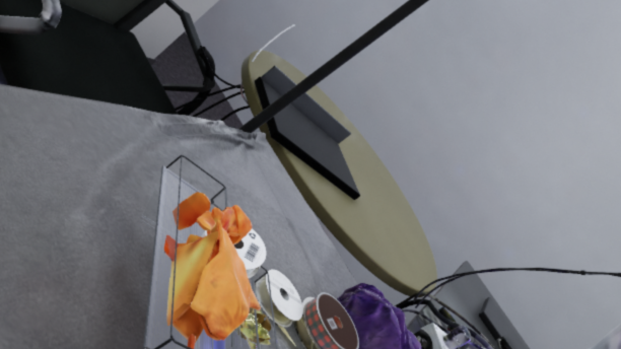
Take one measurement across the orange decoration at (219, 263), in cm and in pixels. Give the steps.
Real size ≈ 11.7 cm
Edge pixels: (215, 339), (222, 211)
Size in pixels = √((222 - 215)² + (339 - 211)²) = 128 px
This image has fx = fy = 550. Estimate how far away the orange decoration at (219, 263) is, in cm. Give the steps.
Depth = focal length · real size / size in pixels = 550 · 11.7 / 128 = 50.3 cm
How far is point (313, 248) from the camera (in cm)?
104.3
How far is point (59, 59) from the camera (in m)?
1.249
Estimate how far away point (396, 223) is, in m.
1.750
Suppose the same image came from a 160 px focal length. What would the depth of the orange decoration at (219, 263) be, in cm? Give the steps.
Depth = focal length · real size / size in pixels = 160 · 11.7 / 128 = 14.6 cm
